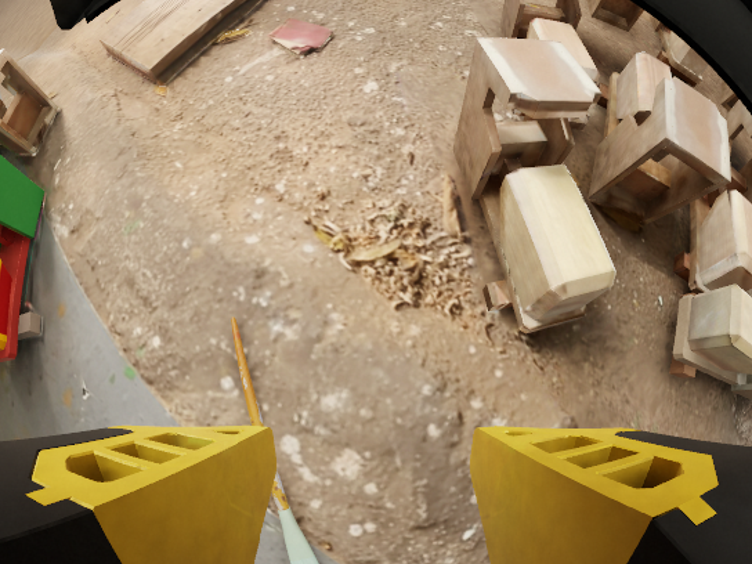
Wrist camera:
Query: How far apart are the jaw tips and pixel (491,307), in mm? Digits only.
Result: 295
Query: How far should you strafe to line up with the paintbrush located at (302,555), in mm? Digits only. Positive means right.
Result: -64
Query: How far is the unpainted wooden toy vehicle located at (546,270) from where the fingertips are, in mm? Digits only.
Result: 240
Query: Tell me whether pixel (521,235) is left or right of the end effector.
Result: right
Query: If you want to line up with pixel (567,250), is it a left or a right move?
Result: right
Query: Report the depth value at the paintbrush located at (302,555). (in mm) Digits only.
Result: 240
